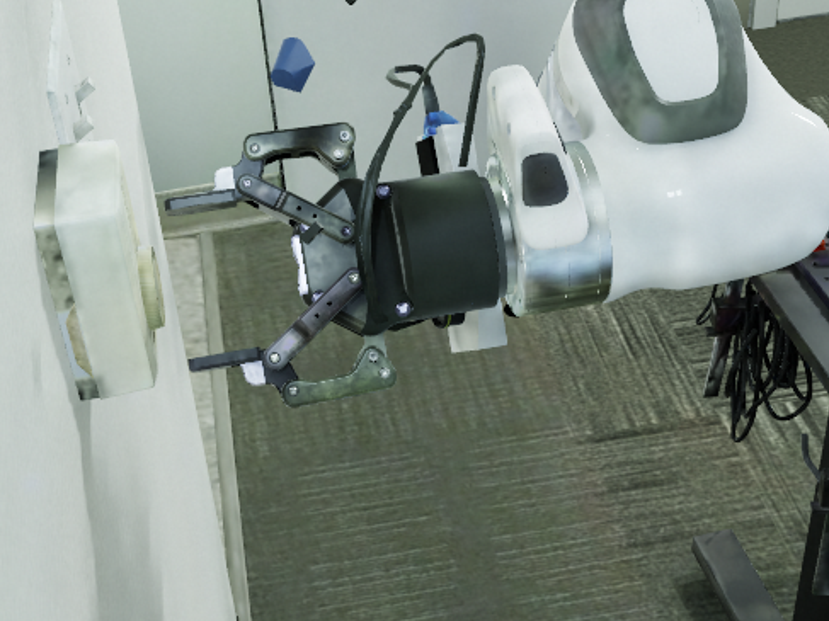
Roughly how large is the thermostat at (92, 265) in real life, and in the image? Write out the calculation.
Real size ≈ 13.2 cm
Endpoints: (66, 144), (121, 394)
Size in pixels = √((121 - 66)² + (394 - 144)²) = 256 px
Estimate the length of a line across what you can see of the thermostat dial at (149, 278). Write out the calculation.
Real size ≈ 4.2 cm
Endpoints: (145, 246), (156, 328)
Size in pixels = √((156 - 145)² + (328 - 246)²) = 83 px
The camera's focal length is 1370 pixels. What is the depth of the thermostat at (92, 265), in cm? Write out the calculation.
Depth = focal length × real size / size in pixels = 1370 × 13.2 / 256 = 70.6 cm
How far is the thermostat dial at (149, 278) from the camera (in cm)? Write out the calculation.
Depth = focal length × real size / size in pixels = 1370 × 4.2 / 83 = 69.3 cm
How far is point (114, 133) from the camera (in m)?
1.121
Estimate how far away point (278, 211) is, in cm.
71.3
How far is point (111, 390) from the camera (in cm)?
71.1
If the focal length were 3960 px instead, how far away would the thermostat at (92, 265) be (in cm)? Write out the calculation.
Depth = focal length × real size / size in pixels = 3960 × 13.2 / 256 = 204.2 cm
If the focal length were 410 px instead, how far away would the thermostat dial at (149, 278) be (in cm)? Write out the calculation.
Depth = focal length × real size / size in pixels = 410 × 4.2 / 83 = 20.7 cm
